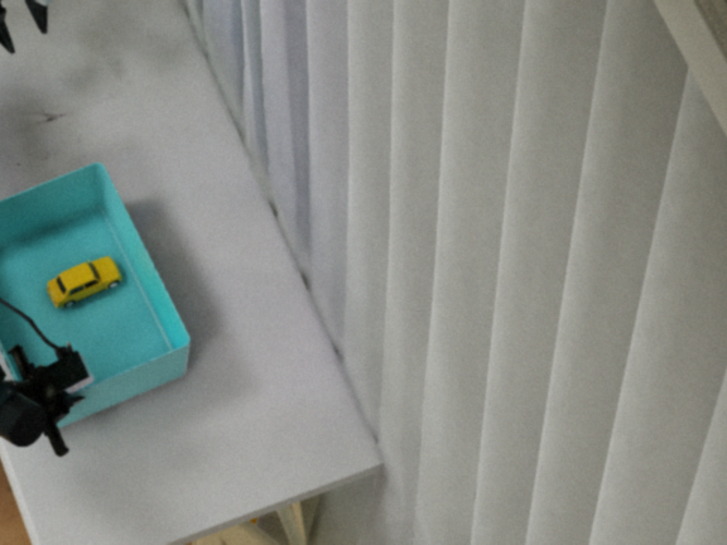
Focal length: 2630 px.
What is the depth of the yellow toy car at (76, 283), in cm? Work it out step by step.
Actual size: about 11.0 cm
Opposite edges: (49, 296), (118, 266)
Size in pixels = sqrt((118 - 49)^2 + (296 - 266)^2) = 75 px
Distance from the camera = focal length * actual size / size in pixels = 2630 * 11.0 / 75 = 385.7 cm
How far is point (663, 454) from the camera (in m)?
2.27
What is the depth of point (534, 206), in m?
2.38
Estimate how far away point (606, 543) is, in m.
2.54
